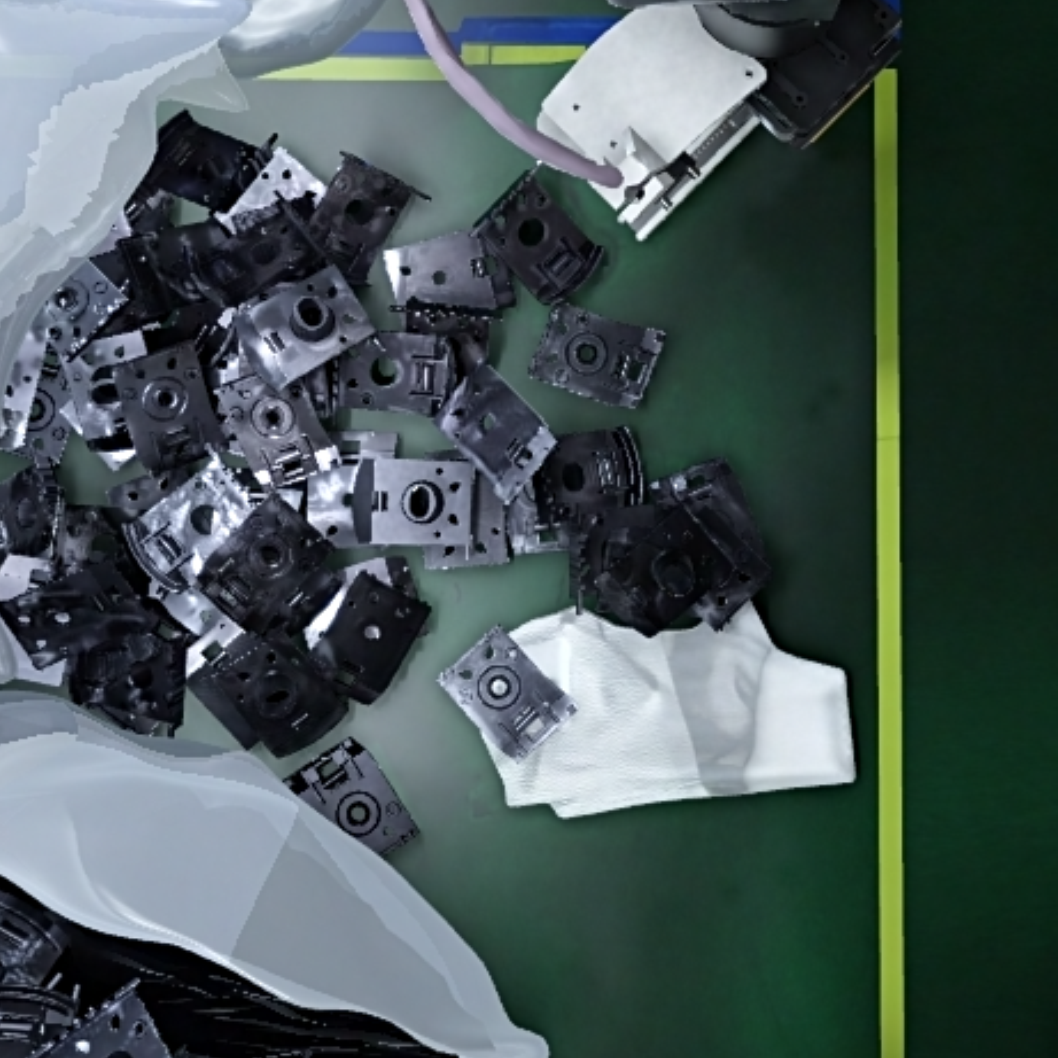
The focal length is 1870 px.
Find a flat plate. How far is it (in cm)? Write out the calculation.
Position in the image: (301, 425)
Edge pixels: (238, 445), (314, 408)
Apparent span = sqrt((314 - 238)^2 + (445 - 408)^2) = 85 px
Actual span: about 3.8 cm
Distance from the camera = focal length * actual span / apparent span = 1870 * 3.8 / 85 = 83.6 cm
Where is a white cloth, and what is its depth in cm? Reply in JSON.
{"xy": [636, 742], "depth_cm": 83.1}
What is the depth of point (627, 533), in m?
0.828
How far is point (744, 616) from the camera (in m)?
0.831
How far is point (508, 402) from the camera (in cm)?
81.3
